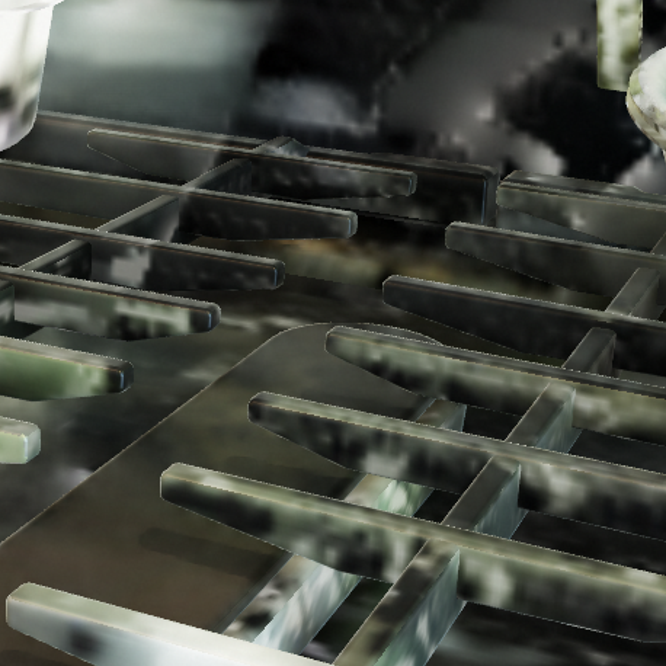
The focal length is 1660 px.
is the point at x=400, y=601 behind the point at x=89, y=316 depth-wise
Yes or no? No
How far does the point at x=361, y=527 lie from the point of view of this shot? 324 mm
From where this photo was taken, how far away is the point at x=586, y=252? 494 mm
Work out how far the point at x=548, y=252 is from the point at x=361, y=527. 193 mm
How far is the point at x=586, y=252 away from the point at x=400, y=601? 220 mm
